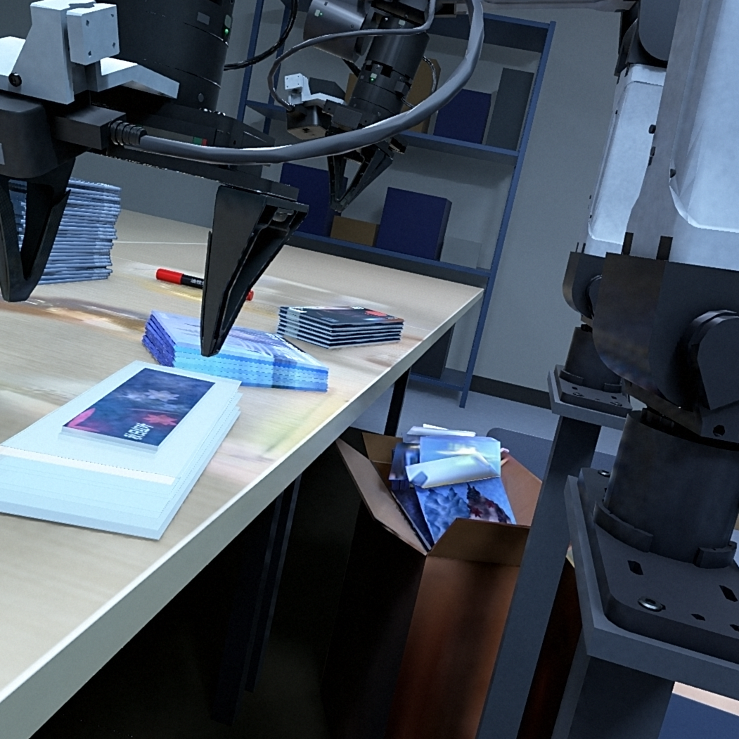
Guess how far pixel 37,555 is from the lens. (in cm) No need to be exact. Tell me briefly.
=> It's 29cm away.
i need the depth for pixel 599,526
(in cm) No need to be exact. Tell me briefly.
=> It's roughly 39cm from the lens.
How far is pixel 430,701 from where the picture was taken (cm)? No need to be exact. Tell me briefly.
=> 106cm from the camera.
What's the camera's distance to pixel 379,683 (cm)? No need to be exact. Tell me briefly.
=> 111cm or so.
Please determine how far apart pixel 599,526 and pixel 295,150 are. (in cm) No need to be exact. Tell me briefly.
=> Around 25cm, point to point.
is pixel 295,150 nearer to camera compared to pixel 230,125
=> yep
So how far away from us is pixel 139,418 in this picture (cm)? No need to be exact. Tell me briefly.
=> About 39cm.
